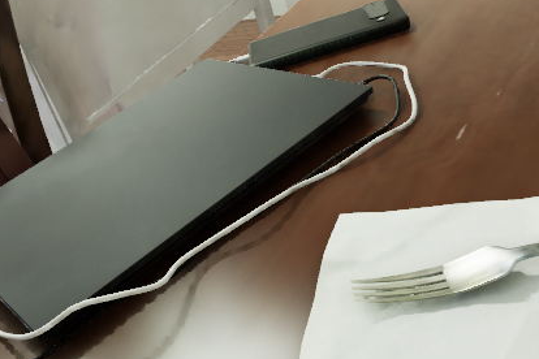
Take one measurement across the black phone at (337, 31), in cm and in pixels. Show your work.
Real size: about 16.4 cm
Endpoints: (248, 59), (404, 11)
Size in the image = sqrt((404 - 248)^2 + (59 - 11)^2) = 163 px
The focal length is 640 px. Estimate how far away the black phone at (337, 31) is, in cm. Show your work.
Distance = focal length * real size / size in the image = 640 * 16.4 / 163 = 64.4 cm
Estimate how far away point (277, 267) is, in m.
0.405
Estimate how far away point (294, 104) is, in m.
0.535
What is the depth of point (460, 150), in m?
0.442
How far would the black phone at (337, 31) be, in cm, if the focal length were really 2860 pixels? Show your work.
Distance = focal length * real size / size in the image = 2860 * 16.4 / 163 = 287.8 cm
